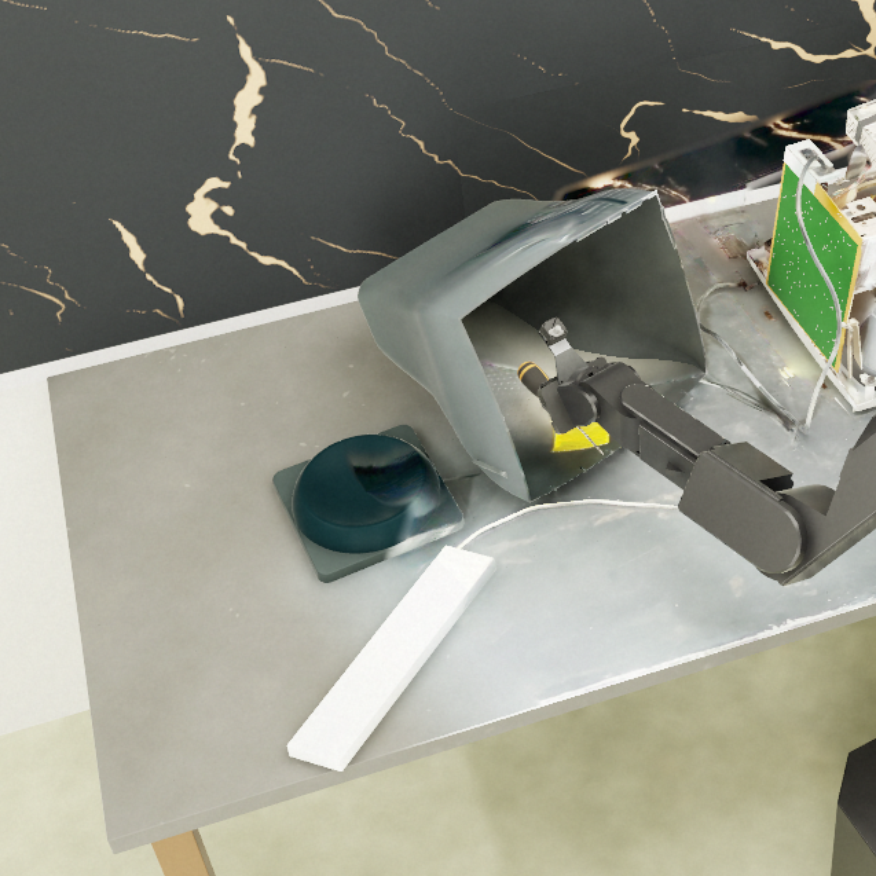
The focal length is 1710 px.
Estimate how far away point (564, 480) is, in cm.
223.4
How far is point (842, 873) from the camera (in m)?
2.573
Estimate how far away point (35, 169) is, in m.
2.228
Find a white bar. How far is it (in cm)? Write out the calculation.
Pixel: (449, 575)
Edges: (310, 762), (475, 554)
Size in the image = √((475 − 310)² + (762 − 554)²) = 265 px
Actual size ≈ 33.3 cm
Distance from the camera = focal length × actual size / size in the image = 1710 × 33.3 / 265 = 214.9 cm
